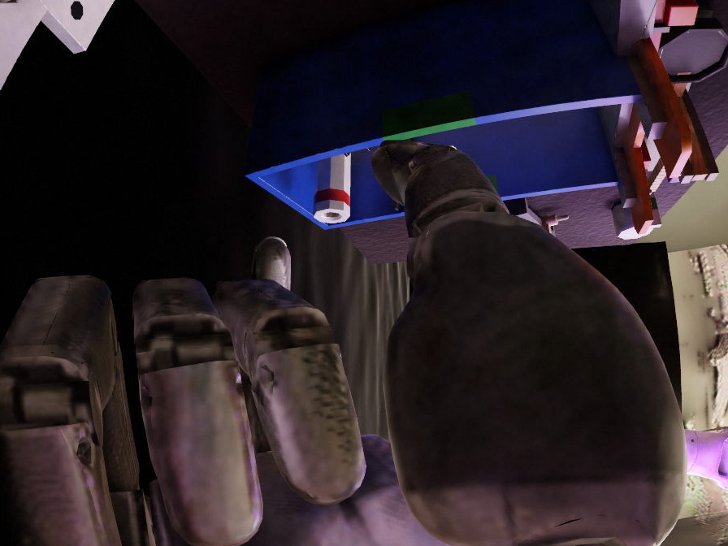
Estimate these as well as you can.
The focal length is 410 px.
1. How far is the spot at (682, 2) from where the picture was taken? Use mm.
149
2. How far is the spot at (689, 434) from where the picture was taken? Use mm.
535
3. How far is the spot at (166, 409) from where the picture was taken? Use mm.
47
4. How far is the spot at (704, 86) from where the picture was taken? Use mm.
299
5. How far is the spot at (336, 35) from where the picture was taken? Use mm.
300
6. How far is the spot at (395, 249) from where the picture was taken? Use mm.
823
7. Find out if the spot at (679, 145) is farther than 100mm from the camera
yes
